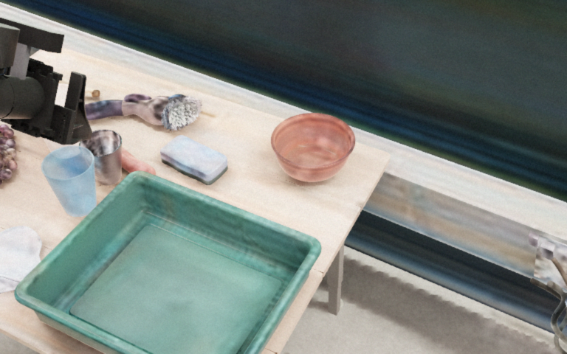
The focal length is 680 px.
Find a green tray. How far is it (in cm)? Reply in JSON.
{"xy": [196, 271], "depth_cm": 100.1}
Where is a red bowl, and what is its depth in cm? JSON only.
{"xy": [296, 150], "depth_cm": 119.4}
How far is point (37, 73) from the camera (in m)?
0.920
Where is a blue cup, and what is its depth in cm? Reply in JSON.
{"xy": [61, 177], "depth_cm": 108.7}
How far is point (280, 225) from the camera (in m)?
0.976
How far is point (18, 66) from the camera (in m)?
0.892
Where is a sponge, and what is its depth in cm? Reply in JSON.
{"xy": [187, 158], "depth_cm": 115.2}
